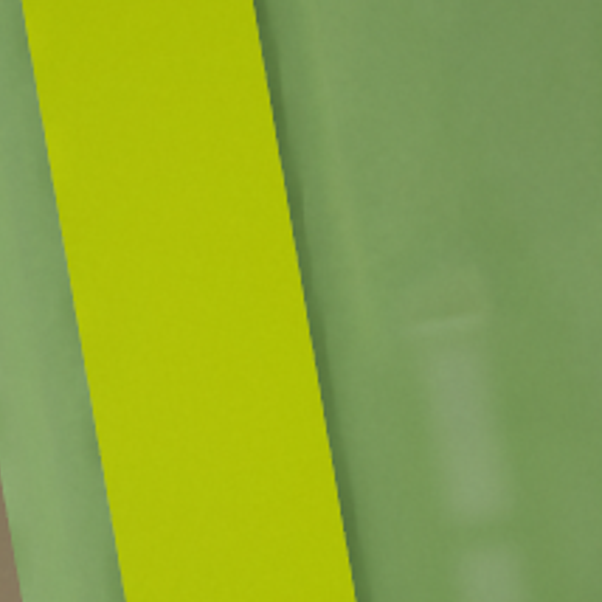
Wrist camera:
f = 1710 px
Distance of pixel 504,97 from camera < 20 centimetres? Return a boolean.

True

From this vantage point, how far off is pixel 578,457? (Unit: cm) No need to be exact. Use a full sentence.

Pixel 578,457 lies at roughly 14 centimetres from the camera.

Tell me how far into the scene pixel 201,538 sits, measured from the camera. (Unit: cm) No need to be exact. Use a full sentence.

The range from the camera to pixel 201,538 is 14 centimetres.

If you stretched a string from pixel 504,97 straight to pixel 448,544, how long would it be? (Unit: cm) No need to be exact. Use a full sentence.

A straight line from pixel 504,97 to pixel 448,544 would be 4 centimetres long.

